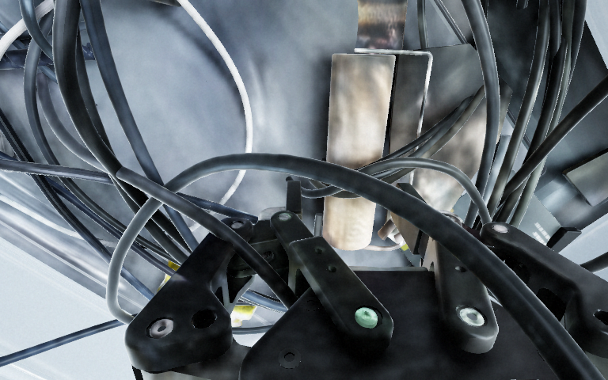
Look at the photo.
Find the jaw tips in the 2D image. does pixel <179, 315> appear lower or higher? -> Lower
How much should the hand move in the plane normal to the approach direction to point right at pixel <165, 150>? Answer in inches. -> 4.4 to the left and 0.5 up
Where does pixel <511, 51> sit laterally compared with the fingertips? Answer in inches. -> 4.0 to the right
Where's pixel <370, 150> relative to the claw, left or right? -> right
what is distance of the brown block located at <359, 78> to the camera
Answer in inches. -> 6.0
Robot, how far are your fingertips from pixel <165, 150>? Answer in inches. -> 4.7
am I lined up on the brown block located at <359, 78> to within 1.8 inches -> No
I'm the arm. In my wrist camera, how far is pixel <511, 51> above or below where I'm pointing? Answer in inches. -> 2.9 up
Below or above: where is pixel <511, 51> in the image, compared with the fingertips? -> Above
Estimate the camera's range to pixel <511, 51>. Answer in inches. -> 7.1
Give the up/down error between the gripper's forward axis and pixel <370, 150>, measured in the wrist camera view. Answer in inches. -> 0.9 up
